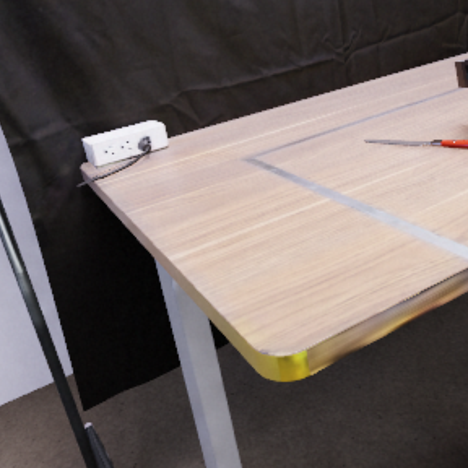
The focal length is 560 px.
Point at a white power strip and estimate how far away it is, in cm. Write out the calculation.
Pixel: (106, 150)
Opposite edges: (87, 160), (165, 134)
Apparent span = √((165 − 87)² + (160 − 134)²) = 82 px
True span ≈ 14.7 cm
Depth = focal length × true span / apparent span = 560 × 14.7 / 82 = 100.4 cm
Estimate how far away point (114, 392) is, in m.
1.138
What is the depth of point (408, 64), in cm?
138.3
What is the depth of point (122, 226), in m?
1.094
